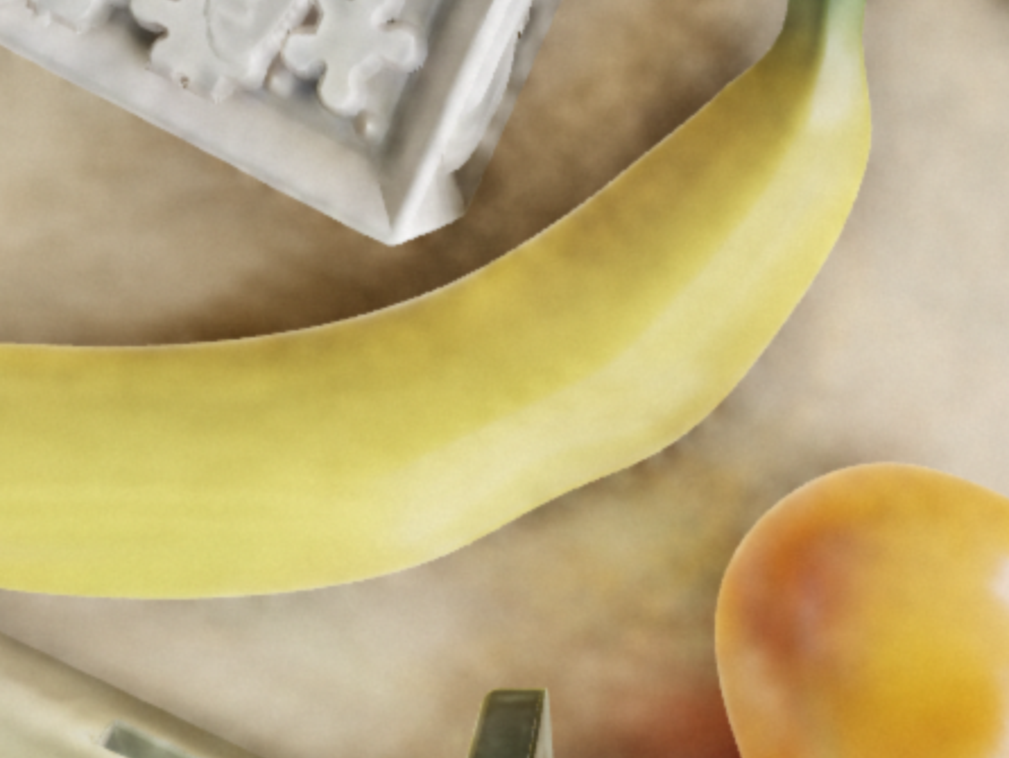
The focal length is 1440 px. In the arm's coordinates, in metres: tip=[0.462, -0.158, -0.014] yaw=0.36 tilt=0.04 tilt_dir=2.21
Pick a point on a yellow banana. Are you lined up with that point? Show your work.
Yellow banana: pixel (593, 367)
Where the gripper would land: (915, 697)
Gap right in the image: about -0.039 m
Gap up in the image: about 0.036 m
Image right, in the arm's axes = (cos(yaw), sin(yaw)) = (cos(0.36), sin(0.36)) = (0.936, 0.352)
Image up, in the arm's axes = (-sin(yaw), cos(yaw)) = (-0.352, 0.936)
Move = gap right * image right + gap up * image up = -0.039 * (0.936, 0.352) + 0.036 * (-0.352, 0.936) = (-0.049, 0.020) m
Goal = tip + move = (0.462, -0.158) + (-0.049, 0.020) = (0.413, -0.138) m
Length of the move = sqrt((-0.049)^2 + 0.020^2) = 0.053 m
Lined up (within 0.02 m)? 0.053 >= 0.02, so no
